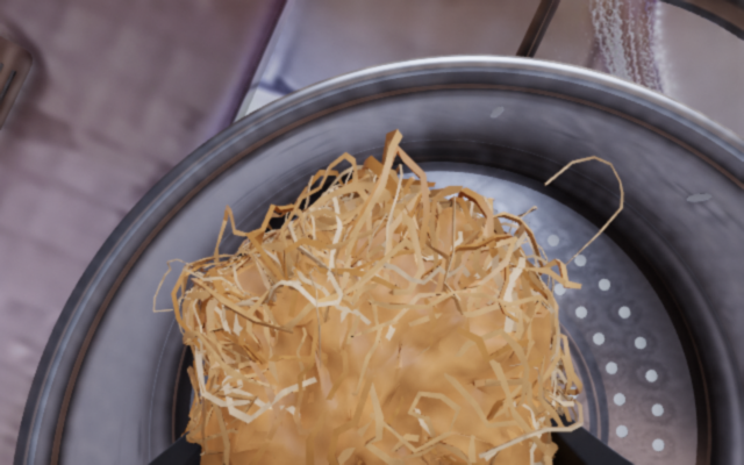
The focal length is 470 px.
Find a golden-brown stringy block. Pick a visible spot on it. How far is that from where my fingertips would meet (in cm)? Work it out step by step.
Where the fingertips would meet: at (377, 412), depth ≈ 11.1 cm
Golden-brown stringy block: at (376, 306), depth ≈ 8.3 cm
Ahead = object depth − fingertip depth = 8.3 − 11.1 = -2.8 cm
Right of the fingertips ≈ -0.1 cm
Down from the fingertips ≈ -3.0 cm
Total distance = √(ahead² + right² + down²) = √((-2.8)² + (-0.1)² + (-3.0)²) = 4.1 cm
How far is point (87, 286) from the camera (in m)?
0.154
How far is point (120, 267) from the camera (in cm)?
16.2
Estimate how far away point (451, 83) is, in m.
0.166
